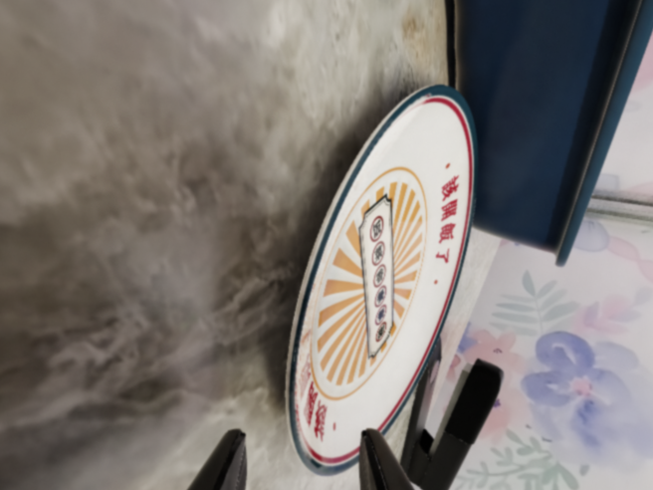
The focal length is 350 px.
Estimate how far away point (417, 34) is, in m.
0.147
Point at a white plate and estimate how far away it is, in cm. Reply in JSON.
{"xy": [363, 367], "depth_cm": 18.1}
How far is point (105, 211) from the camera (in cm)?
6.7
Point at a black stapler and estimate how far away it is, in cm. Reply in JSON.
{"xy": [430, 474], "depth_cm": 32.2}
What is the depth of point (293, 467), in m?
0.160
